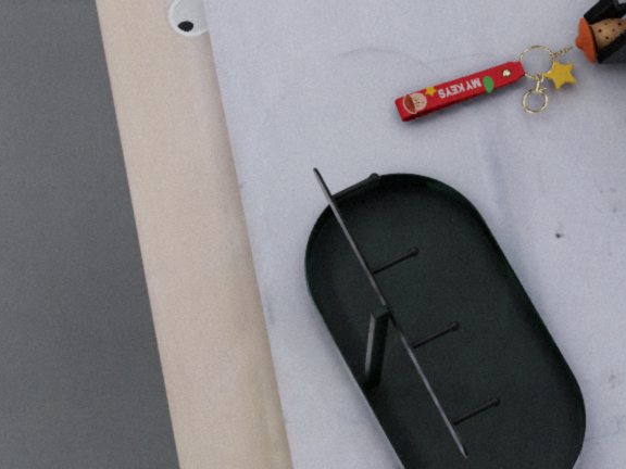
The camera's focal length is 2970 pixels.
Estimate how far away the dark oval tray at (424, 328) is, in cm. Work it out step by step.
Actual size ≈ 15.6 cm
Endpoints: (347, 372), (517, 277)
Apparent size = √((517 - 347)² + (372 - 277)²) = 195 px
Depth = focal length × actual size / apparent size = 2970 × 15.6 / 195 = 237.6 cm
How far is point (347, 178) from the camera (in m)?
2.410
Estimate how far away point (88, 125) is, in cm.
309.3
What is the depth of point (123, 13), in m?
2.477
